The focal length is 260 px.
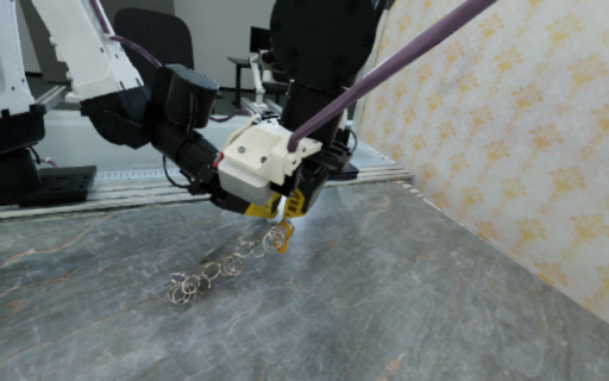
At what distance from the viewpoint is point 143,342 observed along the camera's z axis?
0.936ft

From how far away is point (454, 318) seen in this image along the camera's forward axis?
37.5 cm

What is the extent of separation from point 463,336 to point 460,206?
442mm

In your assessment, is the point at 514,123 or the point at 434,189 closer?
the point at 514,123

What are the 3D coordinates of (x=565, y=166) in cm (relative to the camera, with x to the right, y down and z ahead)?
(50.8, -4.7, 51.3)

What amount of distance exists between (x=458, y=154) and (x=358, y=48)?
2.232 ft

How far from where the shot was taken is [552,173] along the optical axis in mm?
532

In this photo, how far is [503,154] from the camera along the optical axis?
0.61 metres

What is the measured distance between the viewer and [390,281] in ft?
1.37

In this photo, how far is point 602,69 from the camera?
0.46m

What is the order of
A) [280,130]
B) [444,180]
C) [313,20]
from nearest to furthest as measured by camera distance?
[313,20] < [280,130] < [444,180]

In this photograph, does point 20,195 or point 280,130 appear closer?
point 280,130

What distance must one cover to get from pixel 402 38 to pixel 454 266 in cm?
71.1

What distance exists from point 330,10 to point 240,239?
38.0 cm

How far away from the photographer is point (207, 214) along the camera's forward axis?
0.49 m

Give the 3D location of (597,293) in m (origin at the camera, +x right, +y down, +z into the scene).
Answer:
(0.544, 0.191, 0.489)

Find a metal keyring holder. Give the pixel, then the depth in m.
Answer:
[264,231], 0.356 m

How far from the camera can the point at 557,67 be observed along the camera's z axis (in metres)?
0.51
